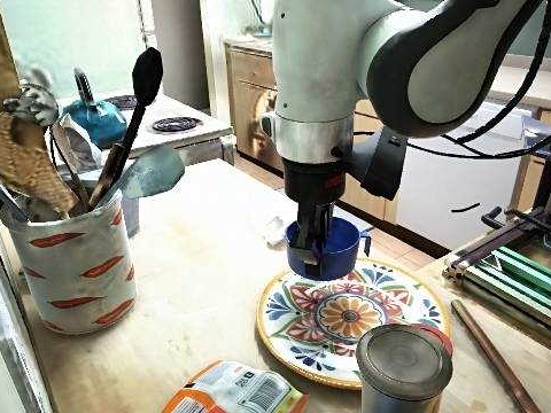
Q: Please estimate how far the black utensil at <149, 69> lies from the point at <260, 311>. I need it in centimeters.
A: 35.4 centimeters
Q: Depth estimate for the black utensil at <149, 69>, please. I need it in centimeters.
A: 55.8 centimeters
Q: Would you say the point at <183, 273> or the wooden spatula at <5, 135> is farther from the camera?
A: the point at <183, 273>
